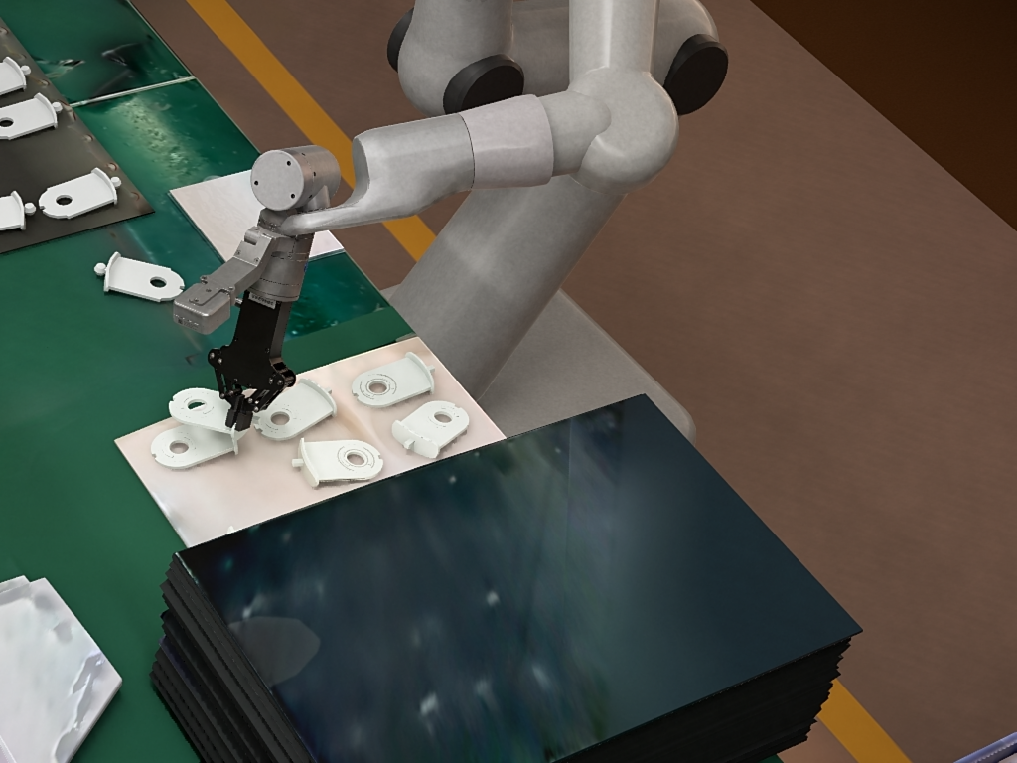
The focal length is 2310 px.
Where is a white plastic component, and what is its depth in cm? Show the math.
Location: (126, 272)
Edges: (94, 269), (183, 285)
Size in the image = √((183 − 94)² + (285 − 269)²) = 90 px
Real size ≈ 10.0 cm
Depth = focal length × real size ÷ size in the image = 2310 × 10.0 ÷ 90 = 256.7 cm
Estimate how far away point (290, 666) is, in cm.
197.9
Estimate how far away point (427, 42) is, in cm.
273.5
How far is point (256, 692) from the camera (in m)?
1.973
